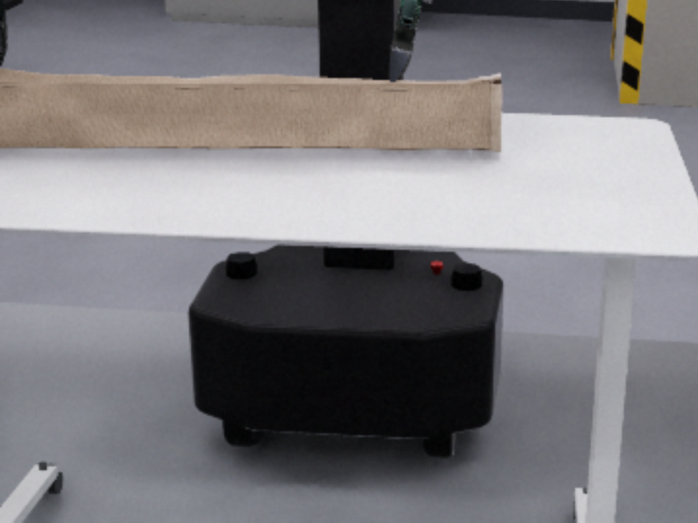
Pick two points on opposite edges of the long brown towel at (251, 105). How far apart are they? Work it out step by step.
Physical size ≈ 10.5 cm
Edges: (251, 74), (251, 147)
Size in the image = 147 - 74 = 73 px
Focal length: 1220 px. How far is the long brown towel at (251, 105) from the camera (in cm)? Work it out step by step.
Distance = focal length × physical size / size in the image = 1220 × 10.5 / 73 = 175.5 cm
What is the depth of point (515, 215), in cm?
156.9
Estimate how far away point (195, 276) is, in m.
3.251
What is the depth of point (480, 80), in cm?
173.4
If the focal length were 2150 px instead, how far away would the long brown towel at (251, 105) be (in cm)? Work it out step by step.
Distance = focal length × physical size / size in the image = 2150 × 10.5 / 73 = 309.2 cm
